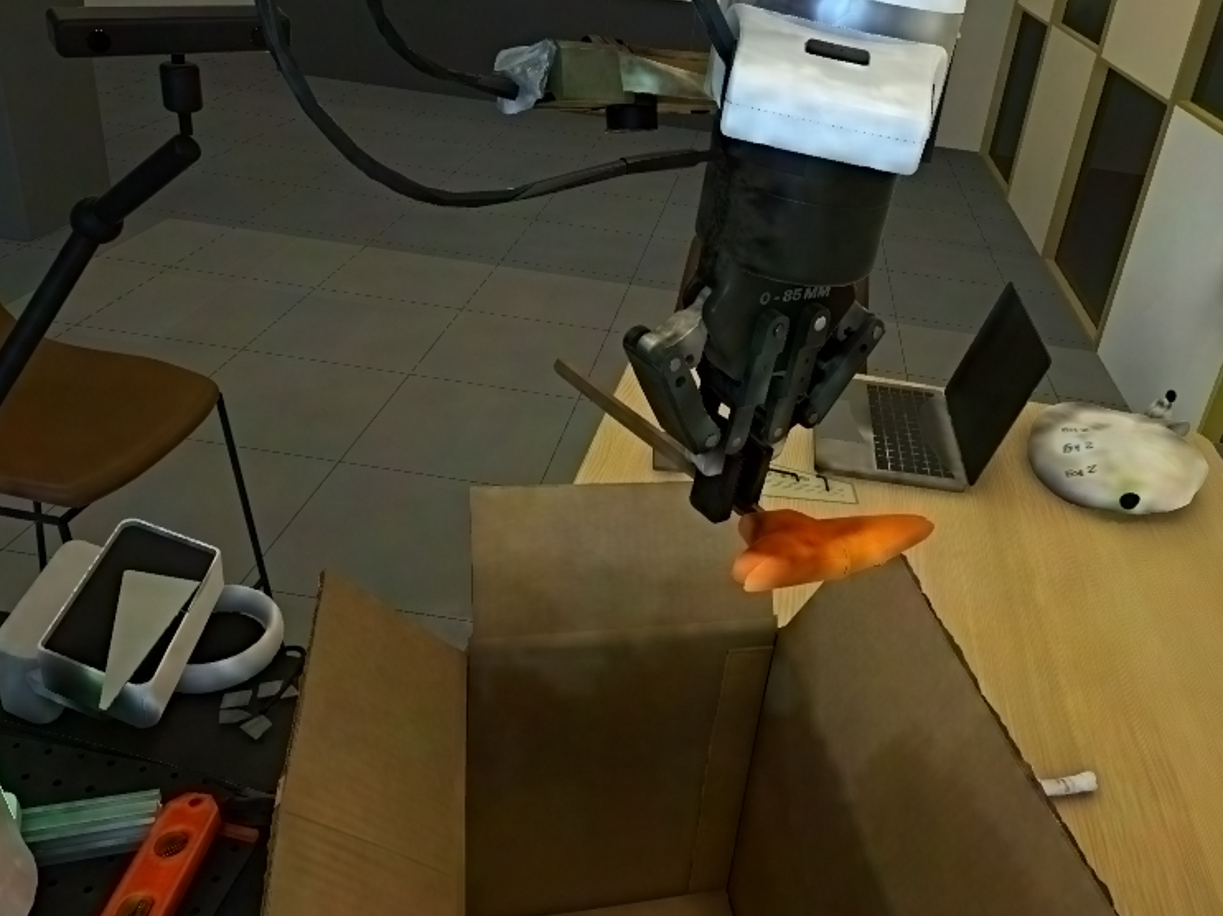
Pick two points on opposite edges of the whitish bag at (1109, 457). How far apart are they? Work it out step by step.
Actual size ≈ 22.9 cm
Opposite edges: (1031, 466), (1194, 448)
Size in pixels = √((1194 − 1031)² + (466 − 448)²) = 164 px
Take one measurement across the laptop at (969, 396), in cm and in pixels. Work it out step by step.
Actual size ≈ 30.5 cm
Opposite edges: (843, 476), (1046, 349)
Size in pixels = √((1046 − 843)² + (476 − 349)²) = 239 px
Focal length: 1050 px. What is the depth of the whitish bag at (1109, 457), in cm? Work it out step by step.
Depth = focal length × actual size / size in pixels = 1050 × 22.9 / 164 = 146.6 cm
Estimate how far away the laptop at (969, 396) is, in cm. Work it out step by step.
Depth = focal length × actual size / size in pixels = 1050 × 30.5 / 239 = 134.0 cm
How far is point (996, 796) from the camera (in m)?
0.494
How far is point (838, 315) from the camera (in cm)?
45.1
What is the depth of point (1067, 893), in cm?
44.3
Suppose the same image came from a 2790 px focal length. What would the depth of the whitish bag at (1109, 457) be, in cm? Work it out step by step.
Depth = focal length × actual size / size in pixels = 2790 × 22.9 / 164 = 389.6 cm
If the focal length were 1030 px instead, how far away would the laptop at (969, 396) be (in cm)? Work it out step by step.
Depth = focal length × actual size / size in pixels = 1030 × 30.5 / 239 = 131.4 cm
